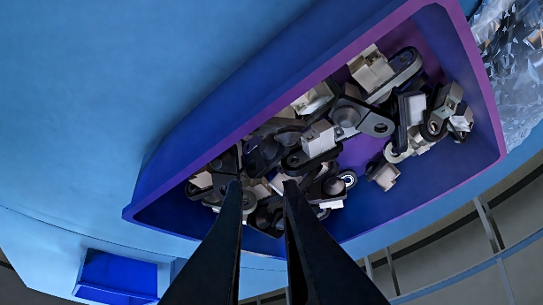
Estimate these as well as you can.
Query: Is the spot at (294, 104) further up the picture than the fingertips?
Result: Yes.
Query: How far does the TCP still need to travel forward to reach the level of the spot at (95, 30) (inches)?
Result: Roughly 3.0 in.
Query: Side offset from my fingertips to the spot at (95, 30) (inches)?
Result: 4.0 in left.
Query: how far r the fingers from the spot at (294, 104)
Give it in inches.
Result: Roughly 2.3 in.
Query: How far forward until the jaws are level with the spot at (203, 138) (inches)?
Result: Roughly 1.7 in.
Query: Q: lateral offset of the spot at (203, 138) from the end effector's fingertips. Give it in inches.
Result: 1.3 in left.
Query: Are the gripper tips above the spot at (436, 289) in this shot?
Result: Yes.
